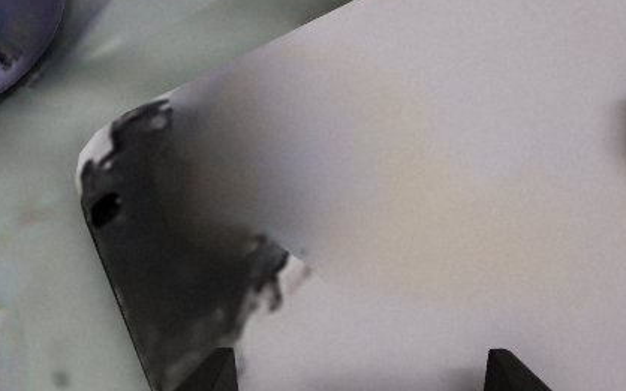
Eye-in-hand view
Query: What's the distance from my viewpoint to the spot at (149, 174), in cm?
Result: 13.5 centimeters
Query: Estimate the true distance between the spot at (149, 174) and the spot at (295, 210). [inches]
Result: 1.2 inches
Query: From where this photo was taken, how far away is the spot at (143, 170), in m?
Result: 0.136 meters
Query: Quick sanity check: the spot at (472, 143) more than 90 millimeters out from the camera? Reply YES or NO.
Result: YES
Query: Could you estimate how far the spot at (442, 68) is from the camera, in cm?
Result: 14.0 centimeters
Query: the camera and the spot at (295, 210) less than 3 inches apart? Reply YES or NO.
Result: NO
